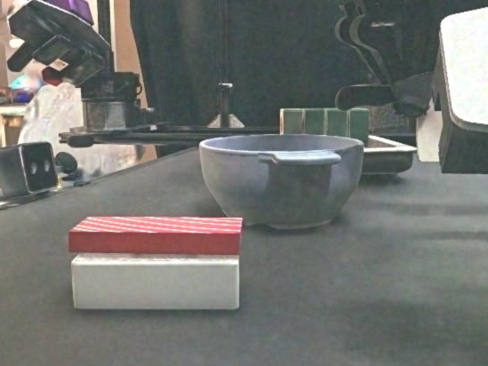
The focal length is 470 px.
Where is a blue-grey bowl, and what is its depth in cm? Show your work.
Pixel: (233, 174)
Edge pixels: (205, 181), (358, 181)
Size in the image = 358 - 205 = 153 px
Real size ≈ 10.3 cm
Distance from the camera = focal length * real size / size in the image = 470 * 10.3 / 153 = 31.6 cm
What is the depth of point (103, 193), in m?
0.44
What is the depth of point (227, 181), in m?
0.31
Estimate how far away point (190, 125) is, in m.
1.05
